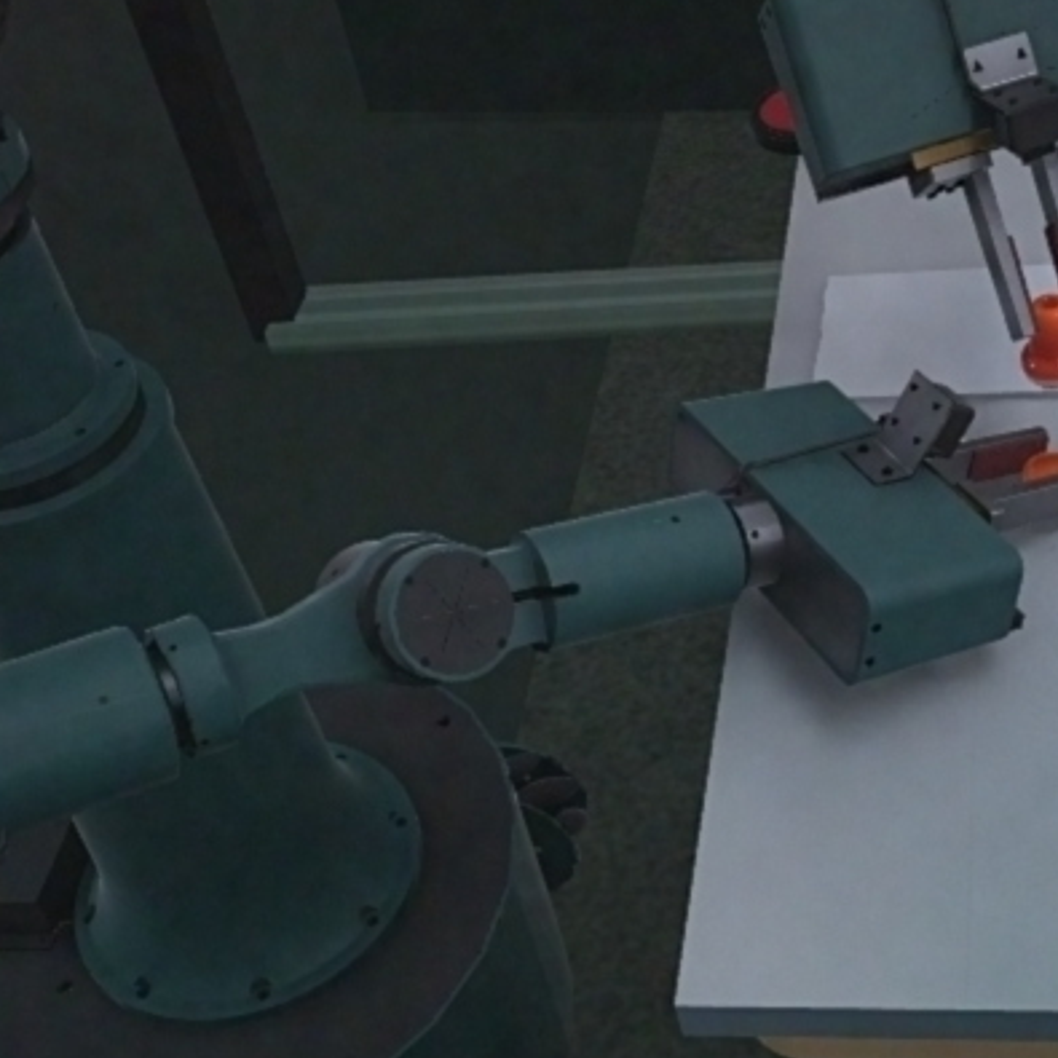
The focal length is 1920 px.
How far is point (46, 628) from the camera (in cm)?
108.9
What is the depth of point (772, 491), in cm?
76.0
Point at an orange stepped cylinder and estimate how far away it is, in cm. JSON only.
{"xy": [1053, 346], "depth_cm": 77.9}
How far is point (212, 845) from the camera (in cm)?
122.1
